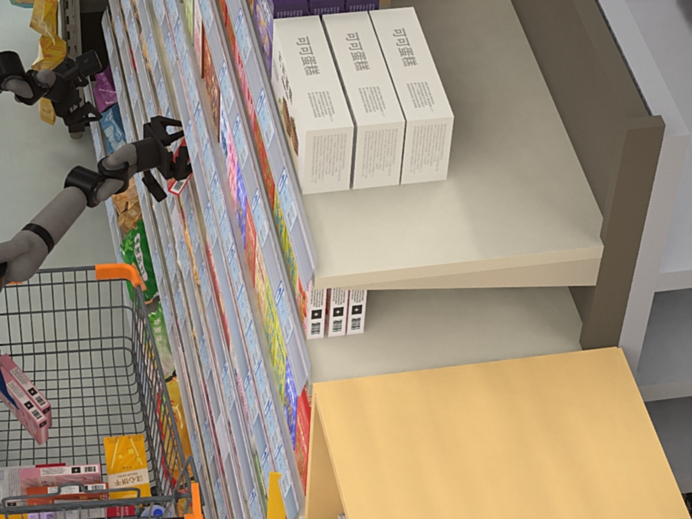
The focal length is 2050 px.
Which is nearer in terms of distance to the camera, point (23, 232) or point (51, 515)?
point (23, 232)

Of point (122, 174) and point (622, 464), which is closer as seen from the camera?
point (622, 464)

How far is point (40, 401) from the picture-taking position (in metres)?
4.073

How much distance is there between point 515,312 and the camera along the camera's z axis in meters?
2.818

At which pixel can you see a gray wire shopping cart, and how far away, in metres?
(105, 269), 4.055 metres

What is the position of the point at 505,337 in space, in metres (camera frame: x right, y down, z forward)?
(0.216, 0.106, 2.784)

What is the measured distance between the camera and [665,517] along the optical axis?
2.565 meters

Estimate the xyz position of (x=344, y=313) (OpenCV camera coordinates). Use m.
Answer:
(-0.001, 0.073, 2.741)

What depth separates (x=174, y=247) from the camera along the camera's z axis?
14.189 ft

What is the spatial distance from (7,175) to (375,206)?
2813 mm

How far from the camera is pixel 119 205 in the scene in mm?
4971

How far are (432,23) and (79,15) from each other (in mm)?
2363

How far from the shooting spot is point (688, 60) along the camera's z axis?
9.895 ft

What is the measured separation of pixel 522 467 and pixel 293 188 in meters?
0.465

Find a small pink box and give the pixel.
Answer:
[8, 363]

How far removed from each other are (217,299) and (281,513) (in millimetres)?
733

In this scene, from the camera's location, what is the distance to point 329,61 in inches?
106.05

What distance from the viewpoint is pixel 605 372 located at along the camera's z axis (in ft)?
8.969

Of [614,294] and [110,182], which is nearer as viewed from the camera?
[614,294]
